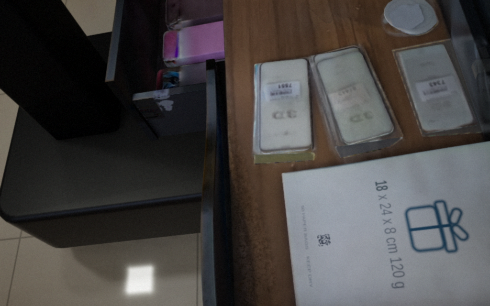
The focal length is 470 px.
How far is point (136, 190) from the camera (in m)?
1.116
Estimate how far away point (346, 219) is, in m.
0.538
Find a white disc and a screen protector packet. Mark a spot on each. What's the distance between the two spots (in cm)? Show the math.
White disc: pixel (406, 12), depth ~ 67.7 cm
Screen protector packet: pixel (278, 117), depth ~ 63.8 cm
Offset across the image ~ 24.1 cm
Depth offset = 67.7 - 63.8 = 3.9 cm
Distance = sqrt(offset across the image**2 + depth offset**2) = sqrt(24.1**2 + 3.9**2) = 24.4 cm
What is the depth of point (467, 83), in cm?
60.3
